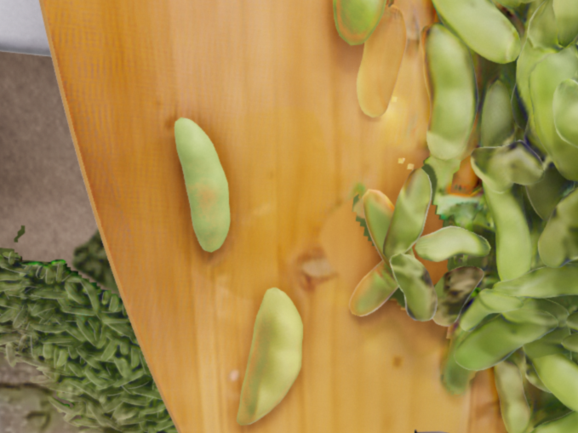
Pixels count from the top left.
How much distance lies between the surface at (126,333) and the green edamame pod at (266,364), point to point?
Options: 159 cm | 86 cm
86 cm
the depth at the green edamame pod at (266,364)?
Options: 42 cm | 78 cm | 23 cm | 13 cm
23 cm
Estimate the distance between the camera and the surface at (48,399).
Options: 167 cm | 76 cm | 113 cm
113 cm
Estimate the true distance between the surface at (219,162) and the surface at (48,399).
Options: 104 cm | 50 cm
104 cm
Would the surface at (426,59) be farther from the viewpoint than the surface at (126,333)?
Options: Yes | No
No
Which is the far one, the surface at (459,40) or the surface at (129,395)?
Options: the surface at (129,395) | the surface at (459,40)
the surface at (129,395)
